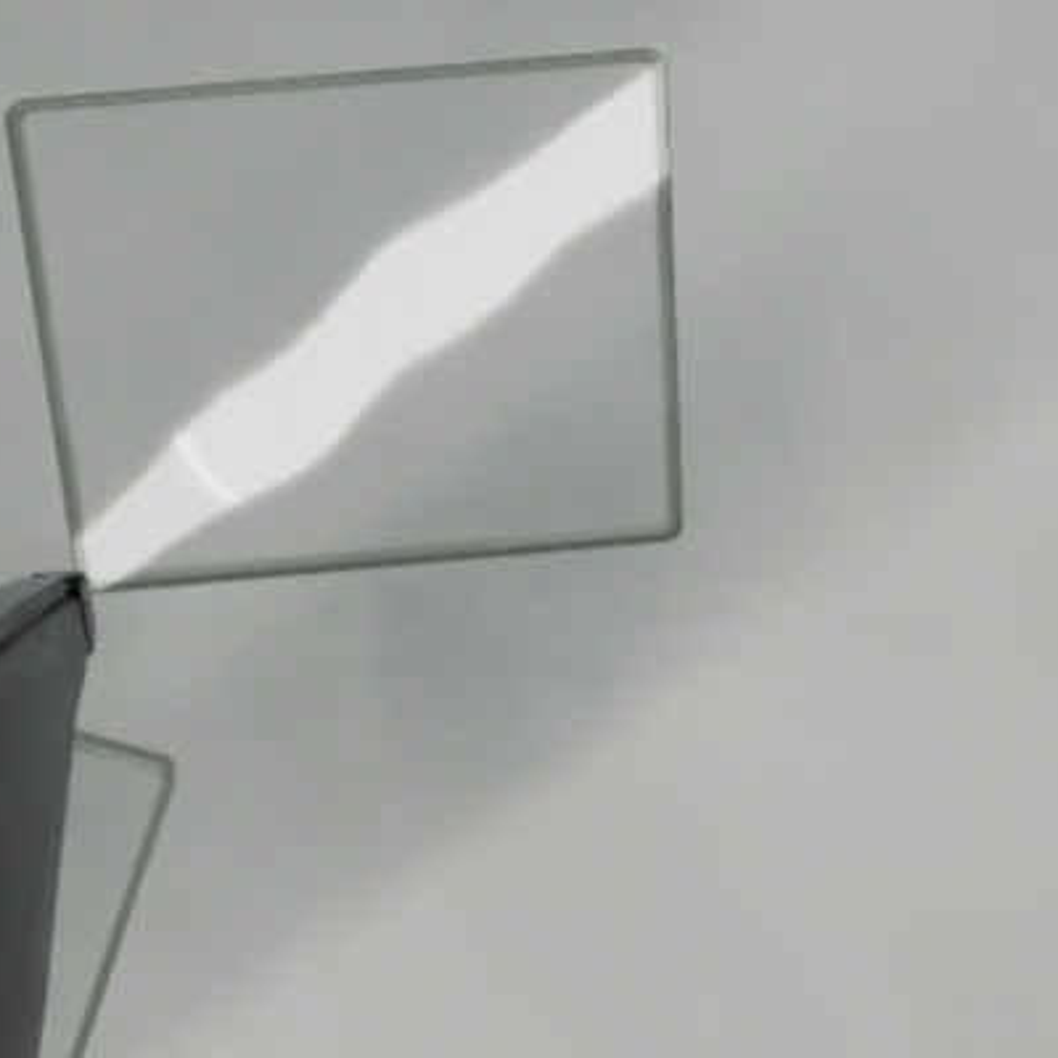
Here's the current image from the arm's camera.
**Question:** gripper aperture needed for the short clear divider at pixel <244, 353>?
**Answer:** 5.1 centimetres

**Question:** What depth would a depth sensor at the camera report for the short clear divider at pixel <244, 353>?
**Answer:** 14.2 centimetres

